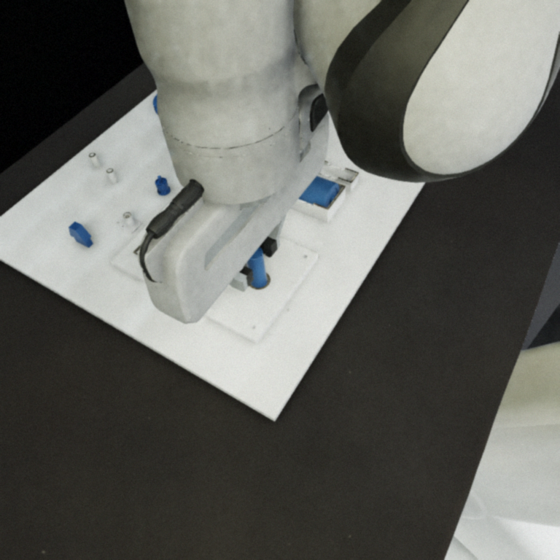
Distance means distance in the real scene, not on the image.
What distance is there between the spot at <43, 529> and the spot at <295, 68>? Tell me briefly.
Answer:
Roughly 14.3 inches.
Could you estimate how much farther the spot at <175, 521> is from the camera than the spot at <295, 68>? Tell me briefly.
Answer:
Around 2.9 inches deeper.
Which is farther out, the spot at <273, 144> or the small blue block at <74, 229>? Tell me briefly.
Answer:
Probably the small blue block at <74, 229>.
